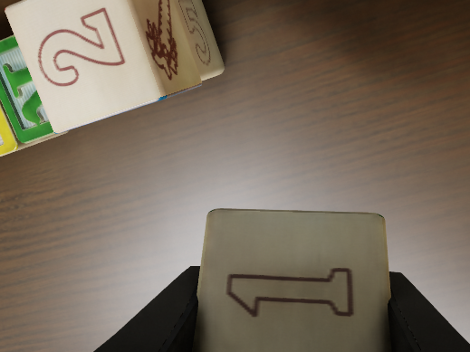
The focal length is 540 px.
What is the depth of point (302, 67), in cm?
17.0
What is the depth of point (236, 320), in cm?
7.9
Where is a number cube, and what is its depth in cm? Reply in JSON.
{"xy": [106, 34], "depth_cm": 11.6}
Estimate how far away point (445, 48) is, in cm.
16.0
